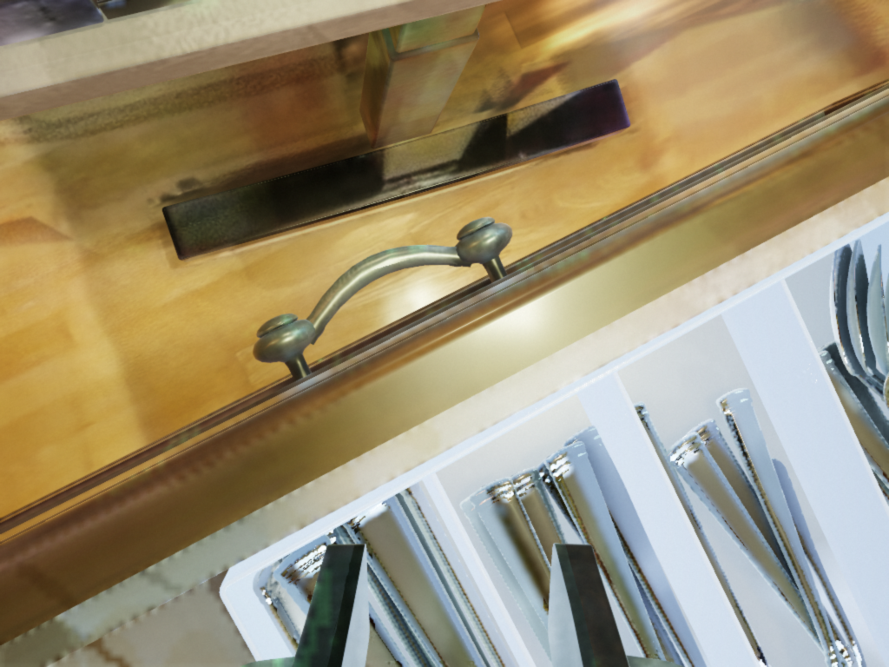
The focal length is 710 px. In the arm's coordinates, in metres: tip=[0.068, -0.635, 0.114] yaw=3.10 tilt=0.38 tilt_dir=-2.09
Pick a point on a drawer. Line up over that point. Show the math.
Drawer: pixel (603, 287)
Spot straight below the gripper: (397, 482)
Offset right in the image ≈ 0.042 m
Offset up in the image ≈ 0.060 m
Image right, in the arm's axes = (cos(yaw), sin(yaw)) = (cos(3.10), sin(3.10)) = (-0.999, 0.042)
Image up, in the arm's axes = (-sin(yaw), cos(yaw)) = (-0.042, -0.999)
Move = offset right * image right + offset up * image up = 0.042 * (-0.999, 0.042) + 0.060 * (-0.042, -0.999) = (-0.044, -0.058) m
Target = tip + move = (0.068, -0.635) + (-0.044, -0.058) = (0.024, -0.693) m
Distance to move = sqrt((-0.044)^2 + (-0.058)^2) = 0.073 m
Already lined up (within 0.02 m)? 0.073 >= 0.02, so no
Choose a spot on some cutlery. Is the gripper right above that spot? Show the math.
Cutlery: pixel (696, 455)
Spot straight below the gripper: (397, 482)
Offset right in the image ≈ 0.123 m
Offset up in the image ≈ 0.001 m
Image right, in the arm's axes = (cos(yaw), sin(yaw)) = (cos(3.10), sin(3.10)) = (-0.999, 0.042)
Image up, in the arm's axes = (-sin(yaw), cos(yaw)) = (-0.042, -0.999)
Move = offset right * image right + offset up * image up = 0.123 * (-0.999, 0.042) + 0.001 * (-0.042, -0.999) = (-0.123, 0.004) m
Target = tip + move = (0.068, -0.635) + (-0.123, 0.004) = (-0.055, -0.631) m
Distance to move = sqrt((-0.123)^2 + 0.004^2) = 0.123 m
Lined up (within 0.02 m)? 0.123 >= 0.02, so no
